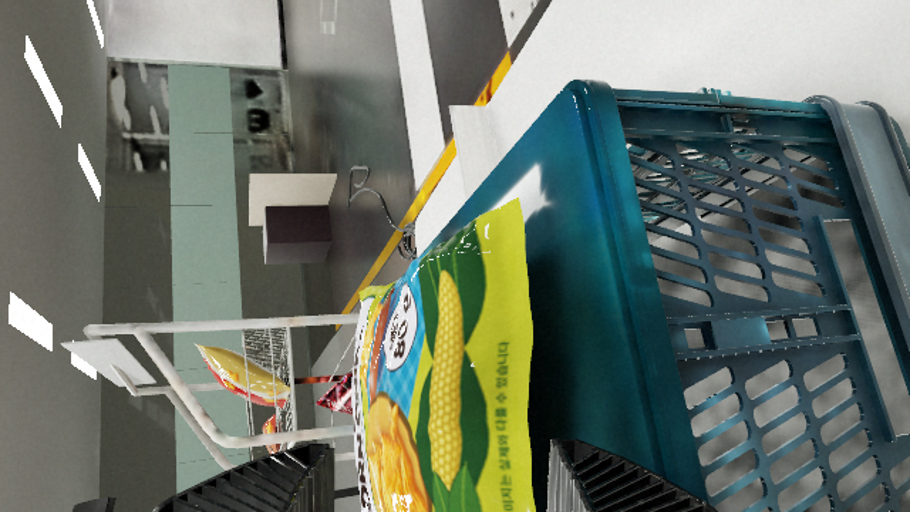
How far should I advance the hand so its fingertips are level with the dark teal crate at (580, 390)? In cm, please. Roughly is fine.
5 centimetres.

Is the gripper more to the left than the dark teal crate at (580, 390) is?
Yes.

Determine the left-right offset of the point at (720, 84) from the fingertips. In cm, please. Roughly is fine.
17 centimetres to the right.

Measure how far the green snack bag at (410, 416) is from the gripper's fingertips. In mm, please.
73 millimetres.

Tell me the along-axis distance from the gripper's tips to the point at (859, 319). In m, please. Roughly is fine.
0.13 metres.

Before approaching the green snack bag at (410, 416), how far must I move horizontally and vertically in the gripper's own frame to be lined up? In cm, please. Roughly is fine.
1 centimetre to the left; 1 centimetre down.

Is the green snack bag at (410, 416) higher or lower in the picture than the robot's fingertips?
The green snack bag at (410, 416) is higher in the picture.

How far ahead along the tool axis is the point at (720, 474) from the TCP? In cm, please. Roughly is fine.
21 centimetres.

